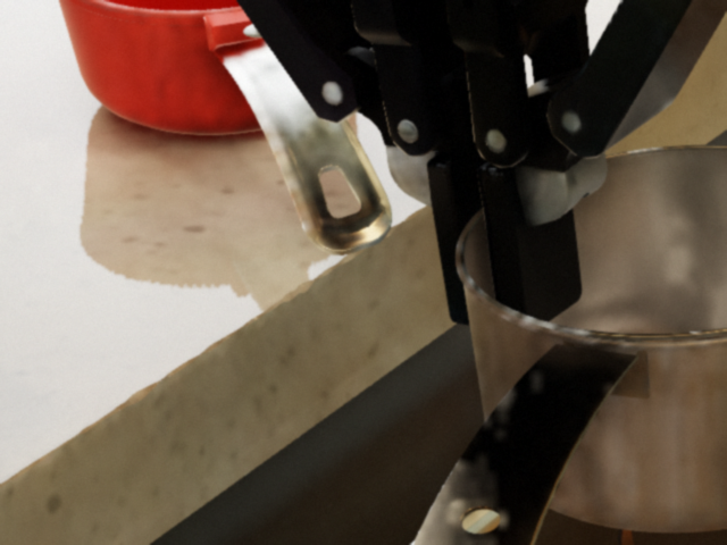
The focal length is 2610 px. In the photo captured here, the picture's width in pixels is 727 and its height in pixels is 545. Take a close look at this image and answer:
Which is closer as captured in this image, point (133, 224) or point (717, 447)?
point (717, 447)

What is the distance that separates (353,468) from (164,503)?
0.090 metres

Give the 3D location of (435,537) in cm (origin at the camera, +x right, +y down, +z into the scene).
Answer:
(1.2, 4.3, 42.5)

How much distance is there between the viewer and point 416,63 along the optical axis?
510mm

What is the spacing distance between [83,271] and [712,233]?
13.6 cm

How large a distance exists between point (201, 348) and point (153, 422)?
0.78 inches

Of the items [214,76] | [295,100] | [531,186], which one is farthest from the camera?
[214,76]

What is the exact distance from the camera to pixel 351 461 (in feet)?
2.021

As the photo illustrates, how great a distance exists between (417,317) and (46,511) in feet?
0.401

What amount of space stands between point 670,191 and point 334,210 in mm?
82

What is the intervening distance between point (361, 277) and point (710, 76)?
151 mm

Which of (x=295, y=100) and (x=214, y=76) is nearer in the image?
(x=295, y=100)

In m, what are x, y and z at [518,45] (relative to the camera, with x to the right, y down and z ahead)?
(0.029, -0.043, 0.496)

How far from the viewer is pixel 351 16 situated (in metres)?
0.543

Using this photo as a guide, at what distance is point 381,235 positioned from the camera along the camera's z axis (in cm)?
54.8

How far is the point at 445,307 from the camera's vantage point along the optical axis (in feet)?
1.986

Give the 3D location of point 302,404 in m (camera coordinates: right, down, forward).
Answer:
(-0.013, 0.029, 0.568)

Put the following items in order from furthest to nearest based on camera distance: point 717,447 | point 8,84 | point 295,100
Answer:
point 8,84, point 295,100, point 717,447

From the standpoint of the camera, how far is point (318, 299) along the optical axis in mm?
563

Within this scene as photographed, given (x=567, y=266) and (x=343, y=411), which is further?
(x=343, y=411)

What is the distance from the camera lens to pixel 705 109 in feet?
2.247

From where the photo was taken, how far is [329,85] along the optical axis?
1.726 feet

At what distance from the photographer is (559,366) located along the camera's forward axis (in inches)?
18.44
